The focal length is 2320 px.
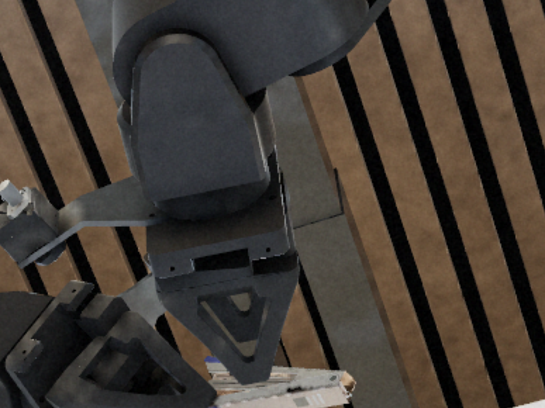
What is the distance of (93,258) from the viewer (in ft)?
8.813

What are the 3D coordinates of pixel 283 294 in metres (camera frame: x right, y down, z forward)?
(0.005, 0.043, 1.095)

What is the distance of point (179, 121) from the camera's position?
3.429 feet

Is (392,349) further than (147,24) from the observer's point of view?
Yes

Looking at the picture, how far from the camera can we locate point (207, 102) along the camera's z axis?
1041mm

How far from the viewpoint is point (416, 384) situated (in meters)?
2.786

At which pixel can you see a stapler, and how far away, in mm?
[323,387], 1155 mm

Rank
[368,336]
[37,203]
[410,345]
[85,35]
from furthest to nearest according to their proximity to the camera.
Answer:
1. [410,345]
2. [85,35]
3. [368,336]
4. [37,203]

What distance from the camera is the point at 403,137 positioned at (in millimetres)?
2612

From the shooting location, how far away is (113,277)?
270.0 centimetres

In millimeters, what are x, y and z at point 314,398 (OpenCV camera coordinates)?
(21, 98, 1161)

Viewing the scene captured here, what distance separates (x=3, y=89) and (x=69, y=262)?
0.744ft

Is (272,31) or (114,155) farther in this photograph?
(114,155)

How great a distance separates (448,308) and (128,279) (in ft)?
1.237

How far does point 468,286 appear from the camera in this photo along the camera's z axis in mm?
2739

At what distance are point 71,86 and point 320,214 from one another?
0.829 metres

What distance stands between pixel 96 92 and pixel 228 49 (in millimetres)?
1548

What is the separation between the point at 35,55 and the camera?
100.46 inches
